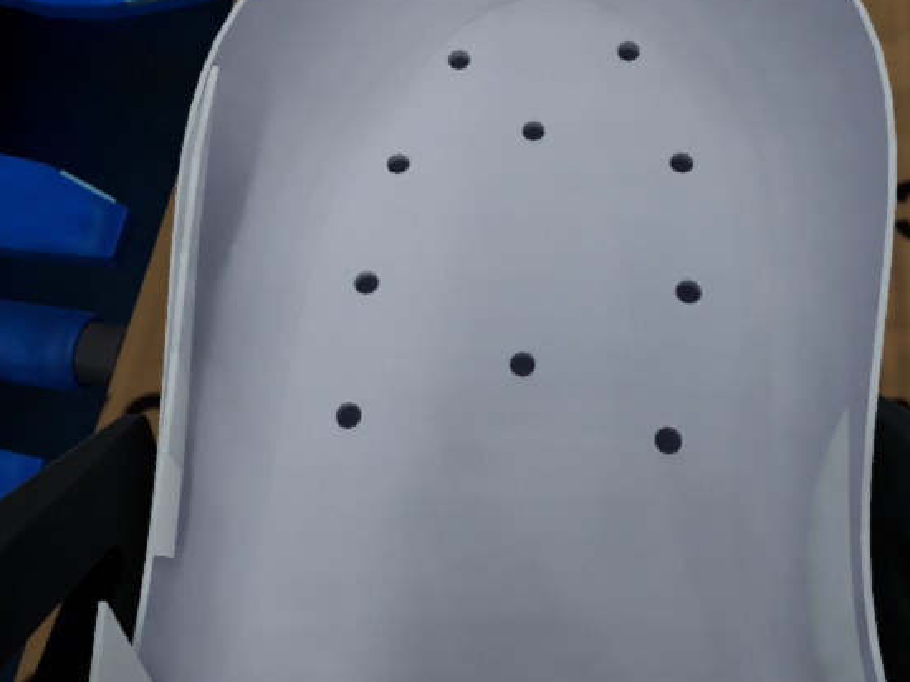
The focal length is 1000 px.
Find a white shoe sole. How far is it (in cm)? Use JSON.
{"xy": [591, 376], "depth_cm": 12.1}
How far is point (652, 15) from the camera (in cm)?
14.5
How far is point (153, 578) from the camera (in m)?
0.106
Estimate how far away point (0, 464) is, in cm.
21.5
